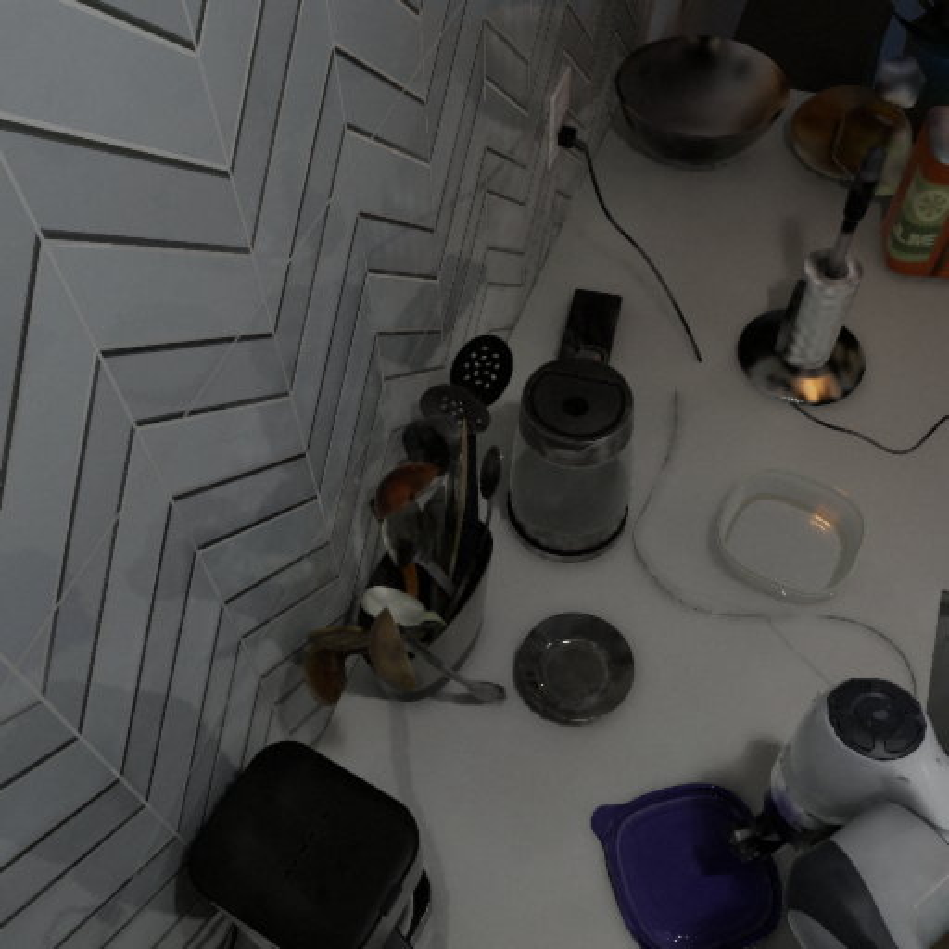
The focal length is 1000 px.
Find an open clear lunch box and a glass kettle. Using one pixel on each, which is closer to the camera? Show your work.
Open clear lunch box: at (771, 512), depth ≈ 129.1 cm
Glass kettle: at (581, 445), depth ≈ 107.3 cm
Depths: 107.3 < 129.1
Answer: glass kettle
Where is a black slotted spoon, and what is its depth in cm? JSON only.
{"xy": [464, 356], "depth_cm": 104.9}
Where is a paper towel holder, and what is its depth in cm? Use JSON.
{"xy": [840, 373], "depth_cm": 140.4}
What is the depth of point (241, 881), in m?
0.810
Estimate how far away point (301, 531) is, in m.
0.900
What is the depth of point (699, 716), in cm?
114.2
